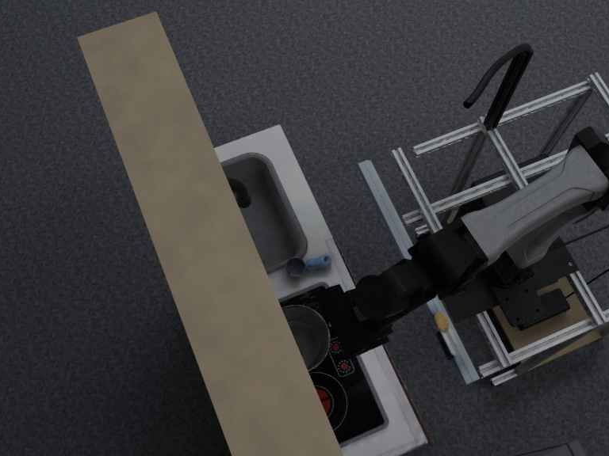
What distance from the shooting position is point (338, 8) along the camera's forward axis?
2309mm

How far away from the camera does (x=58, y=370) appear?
1898mm

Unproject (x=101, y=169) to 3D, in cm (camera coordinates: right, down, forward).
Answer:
(-58.4, -17.1, 210.6)

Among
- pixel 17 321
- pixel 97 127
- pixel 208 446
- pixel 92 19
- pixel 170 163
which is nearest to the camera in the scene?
pixel 170 163

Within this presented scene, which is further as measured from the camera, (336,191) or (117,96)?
(336,191)

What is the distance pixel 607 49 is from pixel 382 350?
1496 millimetres

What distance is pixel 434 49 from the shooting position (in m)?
2.252

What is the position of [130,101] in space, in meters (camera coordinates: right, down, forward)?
(-0.228, -0.166, 0.954)

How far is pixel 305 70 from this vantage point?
222.6cm

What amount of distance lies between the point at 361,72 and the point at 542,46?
22.89 inches

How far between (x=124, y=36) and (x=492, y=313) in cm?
131.4

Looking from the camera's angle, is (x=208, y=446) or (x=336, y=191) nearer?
(x=208, y=446)

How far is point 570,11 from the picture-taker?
230.4cm

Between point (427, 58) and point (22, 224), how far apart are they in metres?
1.292

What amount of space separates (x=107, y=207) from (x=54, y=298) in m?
0.292

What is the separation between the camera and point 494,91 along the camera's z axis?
7.210 feet

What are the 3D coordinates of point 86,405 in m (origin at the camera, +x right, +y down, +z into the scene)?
(-0.556, 0.455, 1.865)

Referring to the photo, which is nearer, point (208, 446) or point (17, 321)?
point (208, 446)

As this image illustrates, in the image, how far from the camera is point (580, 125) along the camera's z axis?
2.155 m

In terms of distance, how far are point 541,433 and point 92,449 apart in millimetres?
1139

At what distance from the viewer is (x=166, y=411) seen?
1.859 metres

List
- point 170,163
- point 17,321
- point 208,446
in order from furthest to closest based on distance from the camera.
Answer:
point 17,321 > point 208,446 > point 170,163

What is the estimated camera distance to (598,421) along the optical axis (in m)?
1.844
